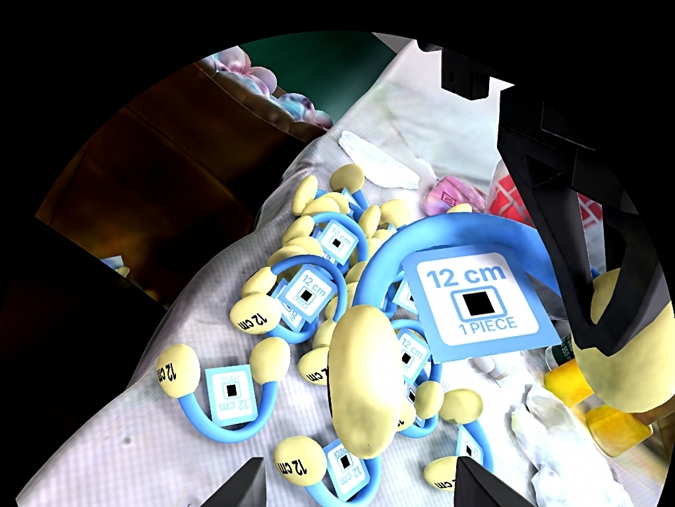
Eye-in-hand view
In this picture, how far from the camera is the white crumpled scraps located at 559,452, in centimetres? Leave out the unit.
64.9
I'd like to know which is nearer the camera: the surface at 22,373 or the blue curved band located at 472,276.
blue curved band located at 472,276
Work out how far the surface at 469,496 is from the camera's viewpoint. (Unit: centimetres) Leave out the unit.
11.3
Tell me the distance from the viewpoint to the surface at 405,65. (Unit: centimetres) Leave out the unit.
130.0
